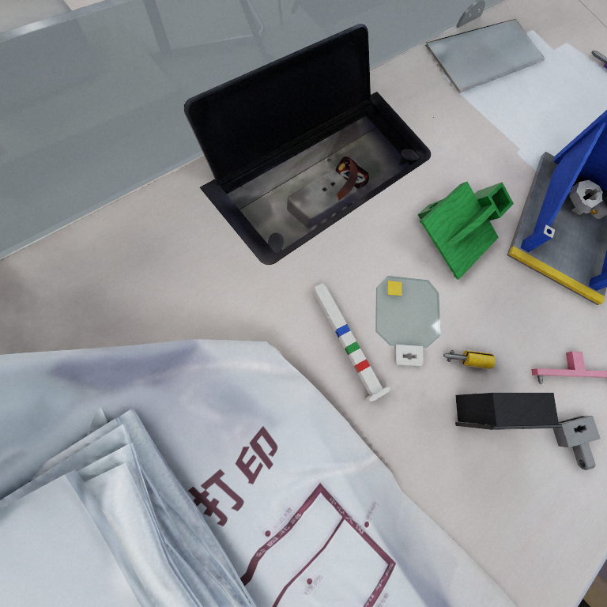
Prompt: Is the black rectangular panel at x=290, y=100 small enough across to fit a 70 millimetres opening?
Response: No.

Prompt: Which object, the black rectangular panel at x=290, y=100 or the grey slab, has more distance to the camera?
Response: The grey slab.

